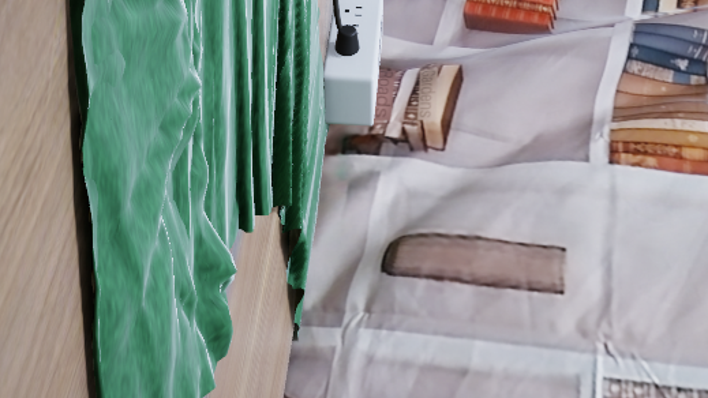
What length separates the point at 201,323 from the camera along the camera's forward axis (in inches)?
16.33

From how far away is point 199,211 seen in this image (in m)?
0.41

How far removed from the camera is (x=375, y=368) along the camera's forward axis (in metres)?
0.79

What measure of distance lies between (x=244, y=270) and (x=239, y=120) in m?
0.11

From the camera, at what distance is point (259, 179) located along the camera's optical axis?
1.769 ft

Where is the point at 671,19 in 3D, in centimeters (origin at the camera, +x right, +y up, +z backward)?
(34.8, 19.6, -105.9)

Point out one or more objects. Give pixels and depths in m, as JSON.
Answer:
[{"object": "green strip", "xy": [153, 141], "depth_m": 0.328}]

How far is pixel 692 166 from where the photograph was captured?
938 millimetres

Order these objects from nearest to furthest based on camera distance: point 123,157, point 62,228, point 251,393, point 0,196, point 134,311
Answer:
point 0,196, point 62,228, point 123,157, point 134,311, point 251,393

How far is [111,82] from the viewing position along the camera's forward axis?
0.29 meters

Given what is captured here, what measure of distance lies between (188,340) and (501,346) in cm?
47.1

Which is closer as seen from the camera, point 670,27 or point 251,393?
point 251,393

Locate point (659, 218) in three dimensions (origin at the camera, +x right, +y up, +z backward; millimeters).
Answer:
(280, -18, -890)

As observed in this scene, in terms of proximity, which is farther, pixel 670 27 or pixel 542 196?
pixel 670 27

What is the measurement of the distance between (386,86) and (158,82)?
2.340ft

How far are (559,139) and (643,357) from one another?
0.849 feet

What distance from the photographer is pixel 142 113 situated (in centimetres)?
31.5

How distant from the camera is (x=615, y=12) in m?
1.13
